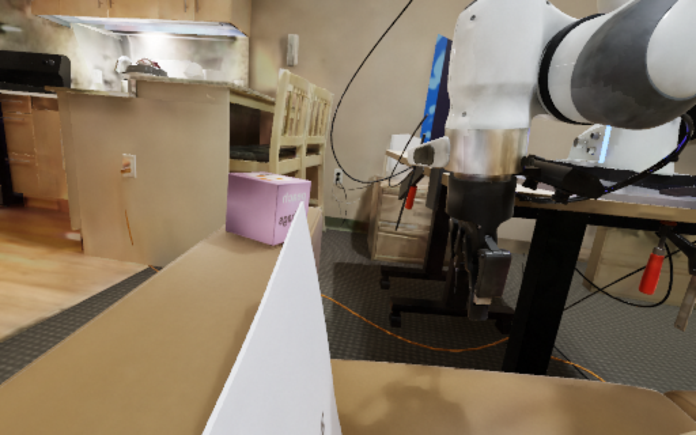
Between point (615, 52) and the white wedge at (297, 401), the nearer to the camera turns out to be the white wedge at (297, 401).
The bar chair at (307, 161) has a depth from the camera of 2.30 m.
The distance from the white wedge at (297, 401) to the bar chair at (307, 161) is 2.21 m.
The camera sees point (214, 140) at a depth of 1.62 m.
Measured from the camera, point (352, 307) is 1.60 m away.
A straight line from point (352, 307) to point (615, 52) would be 1.47 m long.
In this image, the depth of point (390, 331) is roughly 1.44 m.
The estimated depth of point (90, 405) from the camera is 0.13 m.
